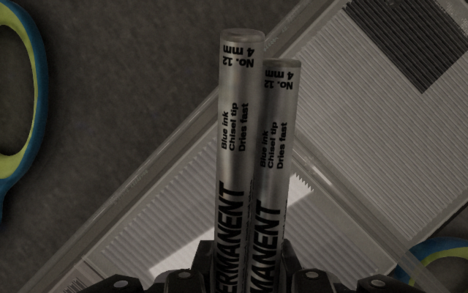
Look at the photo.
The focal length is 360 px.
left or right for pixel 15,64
Left.
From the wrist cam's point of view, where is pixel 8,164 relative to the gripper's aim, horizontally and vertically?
107mm left and 42mm up.
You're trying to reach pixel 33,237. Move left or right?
Left.
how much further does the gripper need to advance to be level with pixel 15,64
~17mm.
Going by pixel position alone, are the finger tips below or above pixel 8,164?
Below.
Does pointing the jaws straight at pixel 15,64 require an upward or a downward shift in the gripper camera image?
Up.
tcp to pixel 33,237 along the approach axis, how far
~24mm.
